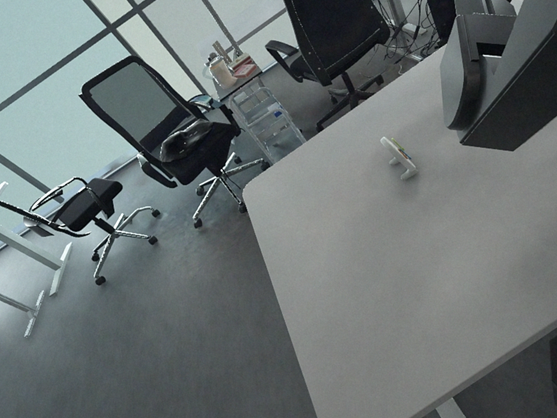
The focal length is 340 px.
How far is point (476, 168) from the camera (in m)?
0.65
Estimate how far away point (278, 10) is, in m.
2.18
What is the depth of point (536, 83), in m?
0.30
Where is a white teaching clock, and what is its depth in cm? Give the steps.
Pixel: (391, 149)
Endpoints: (382, 137), (411, 176)
Apparent size = sqrt((411 - 382)^2 + (176 - 137)^2) = 49 px
True size: about 10.1 cm
Depth = focal length * true size / apparent size = 340 * 10.1 / 49 = 70.1 cm
